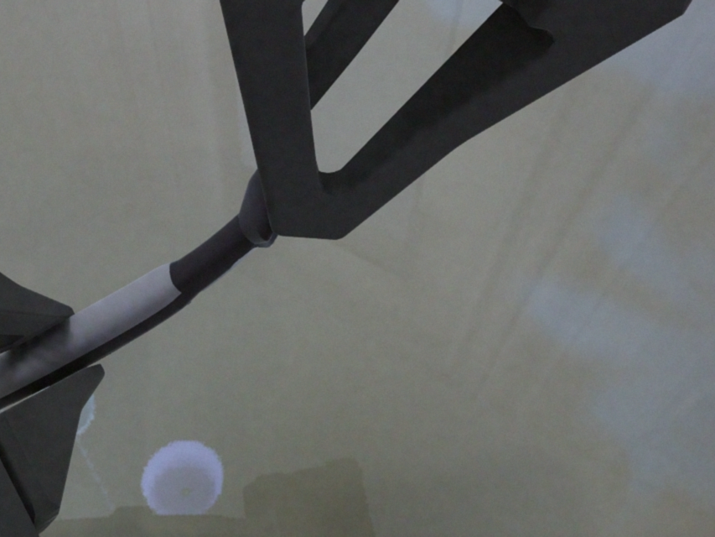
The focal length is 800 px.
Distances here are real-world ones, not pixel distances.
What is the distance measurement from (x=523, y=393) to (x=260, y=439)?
9.5cm

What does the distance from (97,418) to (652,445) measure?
191 millimetres

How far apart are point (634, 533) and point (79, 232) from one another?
0.748 ft

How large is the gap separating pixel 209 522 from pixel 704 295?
0.208 m

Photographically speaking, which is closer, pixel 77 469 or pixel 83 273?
pixel 77 469

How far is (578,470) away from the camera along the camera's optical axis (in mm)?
270

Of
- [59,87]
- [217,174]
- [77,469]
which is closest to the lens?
[77,469]

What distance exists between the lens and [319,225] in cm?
14.9

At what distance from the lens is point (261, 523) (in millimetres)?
251

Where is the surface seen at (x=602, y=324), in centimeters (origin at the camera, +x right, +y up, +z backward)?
(9.3, -2.1, -30.5)

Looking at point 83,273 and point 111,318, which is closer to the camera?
point 111,318

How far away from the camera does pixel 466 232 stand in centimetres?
32.6

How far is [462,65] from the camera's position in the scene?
12.6cm

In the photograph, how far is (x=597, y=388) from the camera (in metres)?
0.289

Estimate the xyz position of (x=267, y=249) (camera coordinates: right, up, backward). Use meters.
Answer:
(-0.035, 0.007, -0.312)

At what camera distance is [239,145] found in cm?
34.3

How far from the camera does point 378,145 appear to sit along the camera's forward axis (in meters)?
0.138
